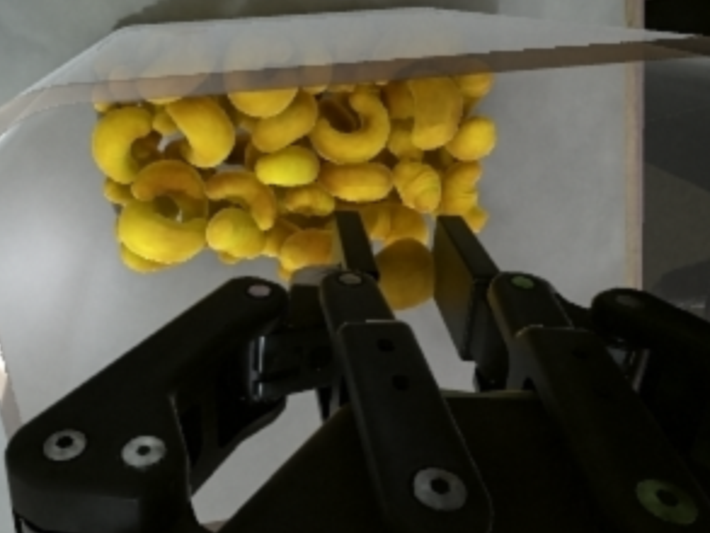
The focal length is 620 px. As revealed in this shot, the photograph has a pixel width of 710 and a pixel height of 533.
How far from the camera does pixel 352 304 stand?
116 millimetres

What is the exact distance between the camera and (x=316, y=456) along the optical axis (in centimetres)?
8.5

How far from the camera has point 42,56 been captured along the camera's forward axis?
8.54 inches

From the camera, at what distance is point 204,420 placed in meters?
0.103

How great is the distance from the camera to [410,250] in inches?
6.56

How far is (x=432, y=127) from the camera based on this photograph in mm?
222

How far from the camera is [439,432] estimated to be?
81 millimetres

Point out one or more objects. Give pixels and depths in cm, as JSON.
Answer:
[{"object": "snack puff", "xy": [110, 146], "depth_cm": 19.8}, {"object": "cheese puff", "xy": [241, 180], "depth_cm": 21.6}]

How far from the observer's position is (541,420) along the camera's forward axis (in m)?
0.096
